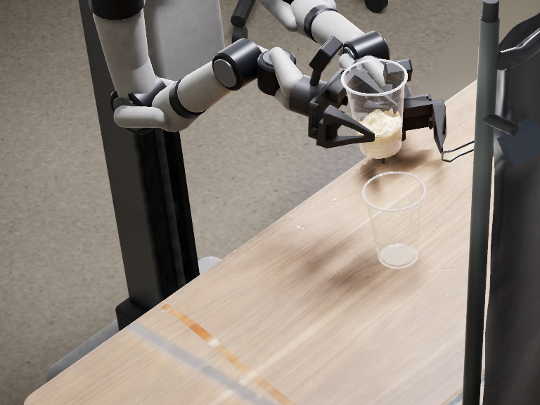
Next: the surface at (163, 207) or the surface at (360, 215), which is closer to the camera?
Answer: the surface at (360, 215)
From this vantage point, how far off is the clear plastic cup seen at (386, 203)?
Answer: 3.11 meters
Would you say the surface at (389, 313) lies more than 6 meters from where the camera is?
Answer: no
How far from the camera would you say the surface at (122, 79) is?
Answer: 3.30 meters
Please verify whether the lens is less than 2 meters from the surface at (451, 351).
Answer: no
